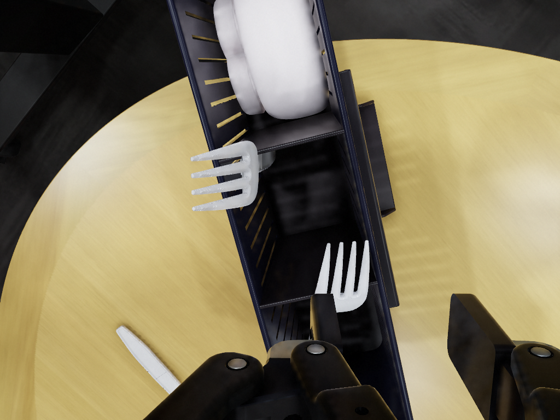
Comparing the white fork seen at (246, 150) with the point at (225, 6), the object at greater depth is the point at (225, 6).
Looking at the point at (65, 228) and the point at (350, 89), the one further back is the point at (65, 228).
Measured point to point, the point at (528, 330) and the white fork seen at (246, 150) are 27 cm apart.
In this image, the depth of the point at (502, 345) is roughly 13 cm.
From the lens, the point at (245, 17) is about 23 cm away.
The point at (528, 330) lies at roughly 36 cm from the camera.
